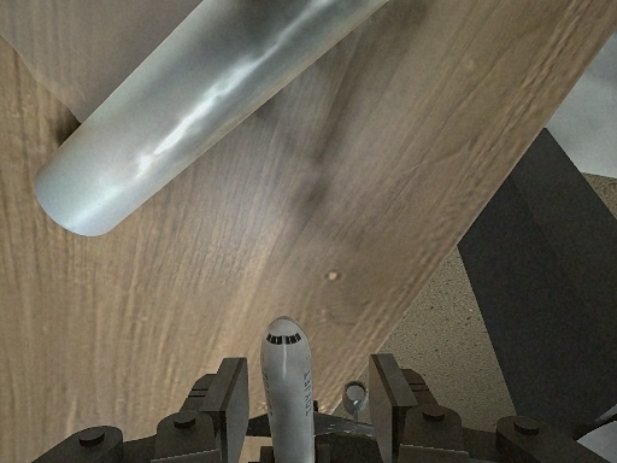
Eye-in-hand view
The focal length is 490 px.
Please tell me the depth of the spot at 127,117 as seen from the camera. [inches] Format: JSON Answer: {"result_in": 7.7}
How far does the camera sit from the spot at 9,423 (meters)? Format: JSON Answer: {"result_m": 0.432}
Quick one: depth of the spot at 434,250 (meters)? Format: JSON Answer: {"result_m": 0.300}
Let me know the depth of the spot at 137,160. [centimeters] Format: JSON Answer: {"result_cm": 20.4}
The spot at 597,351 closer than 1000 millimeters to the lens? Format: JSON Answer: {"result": true}
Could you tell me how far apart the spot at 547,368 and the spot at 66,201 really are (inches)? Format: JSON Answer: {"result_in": 18.6}
